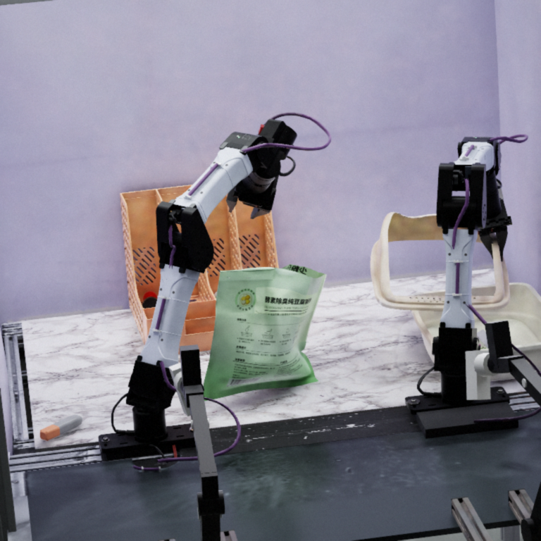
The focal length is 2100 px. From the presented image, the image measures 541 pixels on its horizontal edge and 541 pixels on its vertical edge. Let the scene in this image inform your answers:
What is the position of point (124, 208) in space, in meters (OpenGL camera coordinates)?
(-0.326, 0.138, -4.694)

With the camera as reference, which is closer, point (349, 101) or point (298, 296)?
point (298, 296)

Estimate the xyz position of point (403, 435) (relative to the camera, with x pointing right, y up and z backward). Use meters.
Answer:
(0.257, -0.320, -4.070)

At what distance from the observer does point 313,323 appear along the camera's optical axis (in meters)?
4.650

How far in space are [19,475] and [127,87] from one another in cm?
104.1

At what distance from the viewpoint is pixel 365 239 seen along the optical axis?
16.020 ft

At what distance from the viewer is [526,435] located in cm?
403.6

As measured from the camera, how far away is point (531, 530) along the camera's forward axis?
132.38 inches

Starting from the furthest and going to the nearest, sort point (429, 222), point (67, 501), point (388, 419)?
point (429, 222)
point (388, 419)
point (67, 501)

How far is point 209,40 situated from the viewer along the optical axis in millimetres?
4658

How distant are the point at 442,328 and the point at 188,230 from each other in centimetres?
54.0

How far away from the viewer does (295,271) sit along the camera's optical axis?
4295 mm

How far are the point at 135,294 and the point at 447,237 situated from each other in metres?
0.842

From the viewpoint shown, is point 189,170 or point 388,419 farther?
point 189,170

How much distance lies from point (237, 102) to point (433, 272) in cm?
63.4

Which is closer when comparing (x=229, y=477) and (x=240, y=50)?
(x=229, y=477)

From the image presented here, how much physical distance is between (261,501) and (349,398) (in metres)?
0.481

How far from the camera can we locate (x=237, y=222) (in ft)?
15.739

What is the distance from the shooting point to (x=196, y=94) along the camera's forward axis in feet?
15.402

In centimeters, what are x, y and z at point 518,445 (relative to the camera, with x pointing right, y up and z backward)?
(47.0, -33.3, -399.7)

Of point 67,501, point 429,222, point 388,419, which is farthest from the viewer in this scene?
point 429,222

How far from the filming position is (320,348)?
14.809ft

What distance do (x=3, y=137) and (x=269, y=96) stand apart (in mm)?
601
